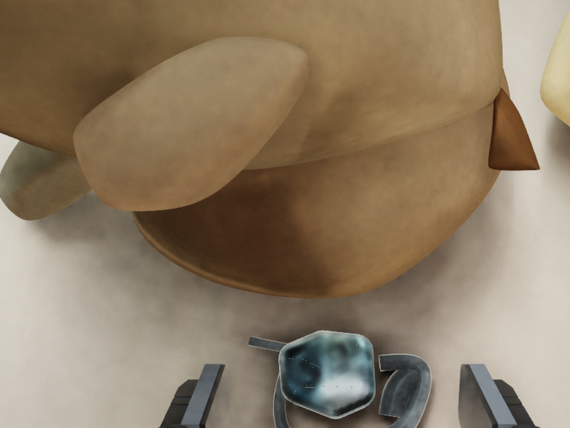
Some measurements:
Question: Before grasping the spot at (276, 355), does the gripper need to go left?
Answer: yes

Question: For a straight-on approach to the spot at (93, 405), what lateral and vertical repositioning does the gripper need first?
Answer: left by 9.5 cm, down by 2.3 cm

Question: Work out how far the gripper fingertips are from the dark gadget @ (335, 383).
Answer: approx. 0.9 cm

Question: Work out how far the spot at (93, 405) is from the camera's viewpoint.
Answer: approx. 23.3 cm

